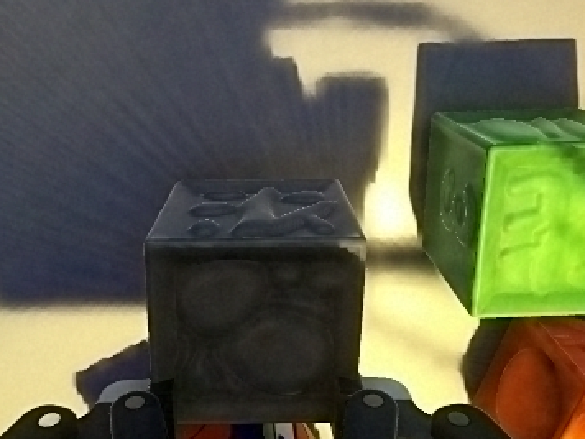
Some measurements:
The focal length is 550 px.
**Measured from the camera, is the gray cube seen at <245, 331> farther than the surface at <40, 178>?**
no

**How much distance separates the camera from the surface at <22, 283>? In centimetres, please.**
22.0 cm

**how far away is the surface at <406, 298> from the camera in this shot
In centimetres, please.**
23.0 cm

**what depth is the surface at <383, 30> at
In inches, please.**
7.5 in

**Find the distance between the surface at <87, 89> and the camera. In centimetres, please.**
19.4 cm

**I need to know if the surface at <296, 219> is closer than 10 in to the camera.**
yes

